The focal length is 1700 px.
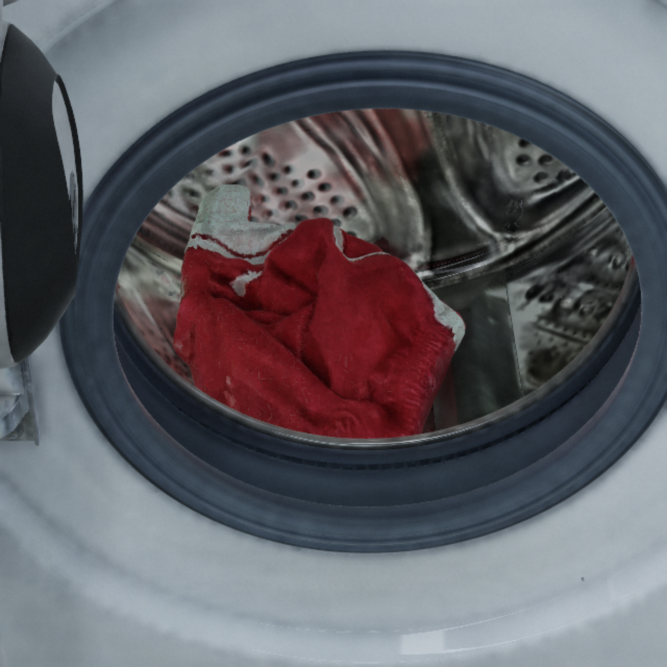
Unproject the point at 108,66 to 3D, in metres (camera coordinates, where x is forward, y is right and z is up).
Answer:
(0.800, -0.106, 0.126)

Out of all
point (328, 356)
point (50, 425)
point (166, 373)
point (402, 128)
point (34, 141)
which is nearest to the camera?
point (34, 141)

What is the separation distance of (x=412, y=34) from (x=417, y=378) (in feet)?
1.386

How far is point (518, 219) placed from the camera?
4.345 feet

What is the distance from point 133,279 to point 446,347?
24.4 centimetres

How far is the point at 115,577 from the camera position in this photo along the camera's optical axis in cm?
101.1

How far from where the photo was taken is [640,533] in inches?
39.48

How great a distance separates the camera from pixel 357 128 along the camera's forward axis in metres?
1.255

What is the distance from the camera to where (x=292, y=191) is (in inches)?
51.63

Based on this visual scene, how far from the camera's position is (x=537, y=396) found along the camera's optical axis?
1.040 metres

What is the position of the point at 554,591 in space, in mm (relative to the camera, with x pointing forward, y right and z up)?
(1033, 135, -157)

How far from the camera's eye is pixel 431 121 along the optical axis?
124.6cm

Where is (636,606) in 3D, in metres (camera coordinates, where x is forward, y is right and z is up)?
(1.012, 0.181, -0.163)

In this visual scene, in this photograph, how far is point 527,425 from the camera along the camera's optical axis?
1045mm

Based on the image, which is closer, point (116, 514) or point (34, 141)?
point (34, 141)

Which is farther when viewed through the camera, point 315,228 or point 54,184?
point 315,228

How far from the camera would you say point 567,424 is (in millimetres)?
1007

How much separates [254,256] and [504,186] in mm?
209

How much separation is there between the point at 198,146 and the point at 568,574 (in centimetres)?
37.2

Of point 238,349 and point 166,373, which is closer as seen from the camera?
point 166,373

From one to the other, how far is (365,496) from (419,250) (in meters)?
0.347

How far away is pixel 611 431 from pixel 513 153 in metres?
0.397

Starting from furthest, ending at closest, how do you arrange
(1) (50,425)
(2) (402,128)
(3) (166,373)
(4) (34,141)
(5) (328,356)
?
(2) (402,128) → (5) (328,356) → (3) (166,373) → (1) (50,425) → (4) (34,141)
